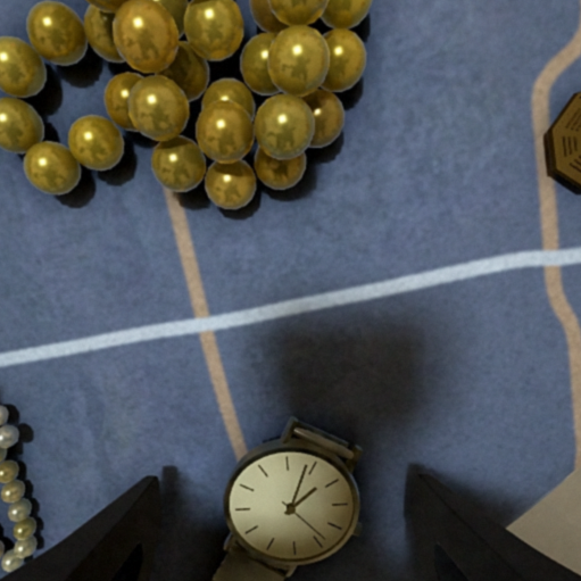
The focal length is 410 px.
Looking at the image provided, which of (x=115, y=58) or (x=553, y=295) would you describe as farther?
(x=553, y=295)

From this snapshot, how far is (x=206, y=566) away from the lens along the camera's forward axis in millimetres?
118

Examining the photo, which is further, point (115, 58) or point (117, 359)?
point (117, 359)

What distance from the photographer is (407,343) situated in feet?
0.345

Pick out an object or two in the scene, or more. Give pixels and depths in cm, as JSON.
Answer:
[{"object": "wristwatch", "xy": [317, 511], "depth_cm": 10.2}]

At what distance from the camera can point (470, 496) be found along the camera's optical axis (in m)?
0.115

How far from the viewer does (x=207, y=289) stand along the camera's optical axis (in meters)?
0.100

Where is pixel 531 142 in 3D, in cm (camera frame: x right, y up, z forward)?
(5.3, 3.3, 9.7)

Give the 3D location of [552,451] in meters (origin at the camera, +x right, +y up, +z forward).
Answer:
(0.069, -0.043, 0.112)

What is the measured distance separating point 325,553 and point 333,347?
0.052 metres

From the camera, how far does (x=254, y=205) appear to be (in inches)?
3.81

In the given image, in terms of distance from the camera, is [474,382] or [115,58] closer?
[115,58]

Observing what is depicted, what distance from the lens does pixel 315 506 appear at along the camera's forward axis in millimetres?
102

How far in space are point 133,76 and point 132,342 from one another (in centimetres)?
6.0

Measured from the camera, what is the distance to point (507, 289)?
0.103 meters

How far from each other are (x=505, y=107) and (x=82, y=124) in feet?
0.296

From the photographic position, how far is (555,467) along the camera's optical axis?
11.3 cm

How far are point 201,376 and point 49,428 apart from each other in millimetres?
46
